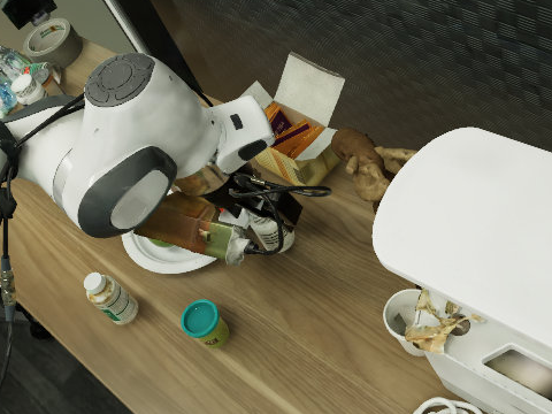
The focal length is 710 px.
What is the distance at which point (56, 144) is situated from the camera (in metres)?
0.69

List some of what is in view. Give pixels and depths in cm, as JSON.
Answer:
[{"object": "dark angular block", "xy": [39, 4], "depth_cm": 145.7}, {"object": "white rope", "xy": [431, 403], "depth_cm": 77.9}, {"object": "yellow open carton", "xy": [309, 98], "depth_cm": 98.6}, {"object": "withered plant", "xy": [436, 339], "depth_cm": 67.0}]

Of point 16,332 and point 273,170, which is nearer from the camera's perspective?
point 273,170

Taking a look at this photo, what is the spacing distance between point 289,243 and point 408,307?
0.20 metres

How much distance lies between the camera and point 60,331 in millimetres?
1018

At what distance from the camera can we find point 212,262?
99.9 centimetres

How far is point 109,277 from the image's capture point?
3.098ft

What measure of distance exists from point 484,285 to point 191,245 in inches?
13.72

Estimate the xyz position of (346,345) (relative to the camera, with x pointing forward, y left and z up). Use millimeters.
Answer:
(863, -86, -168)

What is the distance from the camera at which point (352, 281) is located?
0.91 meters

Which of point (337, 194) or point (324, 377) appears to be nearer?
point (324, 377)

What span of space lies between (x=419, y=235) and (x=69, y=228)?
0.72 m

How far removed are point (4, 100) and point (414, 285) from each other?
892mm

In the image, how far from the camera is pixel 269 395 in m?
0.86

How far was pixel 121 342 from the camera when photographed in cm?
97.3

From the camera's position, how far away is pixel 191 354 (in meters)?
0.93

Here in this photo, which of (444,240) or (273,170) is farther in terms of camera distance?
(273,170)

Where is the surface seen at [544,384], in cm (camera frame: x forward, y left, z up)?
(65.1, -24.4, -16.1)
